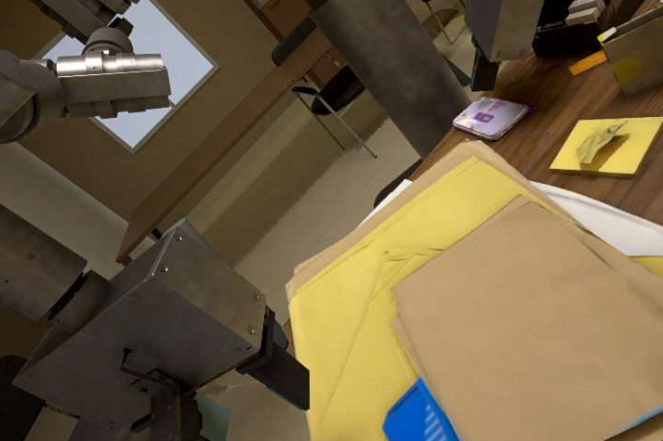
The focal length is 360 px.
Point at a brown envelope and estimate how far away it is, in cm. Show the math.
Location: (505, 368)
Edges: (500, 220), (607, 439)
Size in the image = sqrt((607 - 500)**2 + (439 - 220)**2) = 244 px
Real size ~ 17.3 cm
Depth = focal length * real size / size in the image = 360 * 17.3 / 244 = 25.5 cm
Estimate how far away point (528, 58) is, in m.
0.592
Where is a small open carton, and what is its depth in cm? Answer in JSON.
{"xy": [656, 62], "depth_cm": 38.1}
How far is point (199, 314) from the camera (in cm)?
20.6
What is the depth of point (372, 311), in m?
0.388
